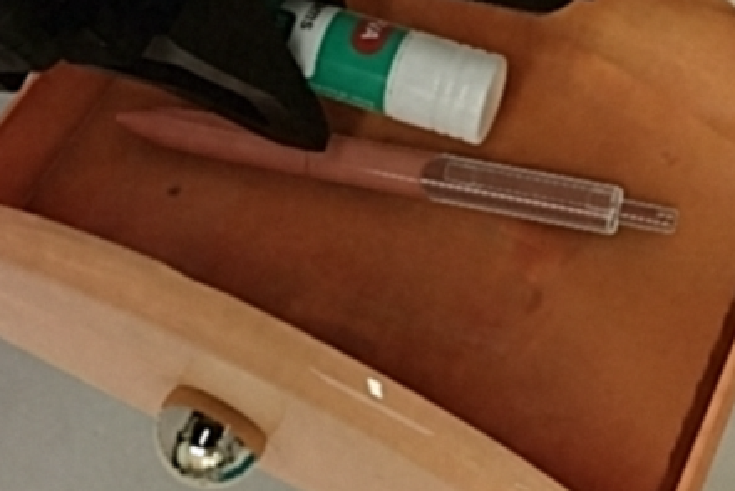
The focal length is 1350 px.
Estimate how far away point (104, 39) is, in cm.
23.1
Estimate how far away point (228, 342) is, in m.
0.248
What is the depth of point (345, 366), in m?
0.243
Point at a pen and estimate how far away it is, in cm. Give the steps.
Position in the image: (417, 166)
Endpoints: (115, 116), (676, 221)
Apparent size = √((676 - 115)² + (221 - 116)²) = 571 px
True size ≈ 14.7 cm
Distance = focal length · true size / apparent size = 1350 · 14.7 / 571 = 34.8 cm
